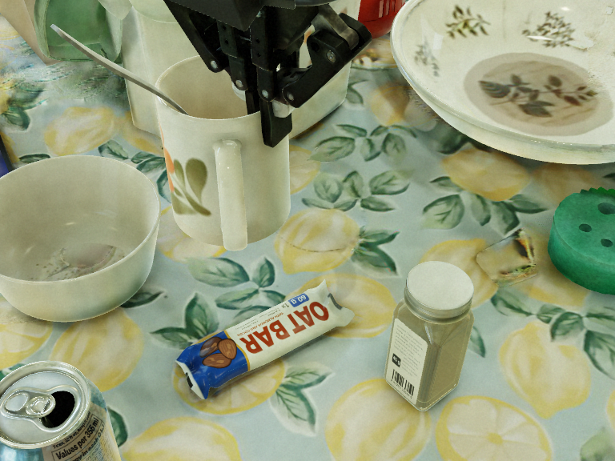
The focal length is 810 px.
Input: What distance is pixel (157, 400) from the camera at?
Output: 57.6cm
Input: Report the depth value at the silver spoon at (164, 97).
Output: 47.7cm
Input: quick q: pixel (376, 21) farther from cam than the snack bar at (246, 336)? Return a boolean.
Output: true
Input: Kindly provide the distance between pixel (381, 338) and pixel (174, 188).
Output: 20.2cm
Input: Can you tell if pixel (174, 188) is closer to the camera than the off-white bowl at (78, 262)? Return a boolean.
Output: true
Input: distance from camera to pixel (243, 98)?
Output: 48.6cm
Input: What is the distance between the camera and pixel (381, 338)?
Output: 61.8cm
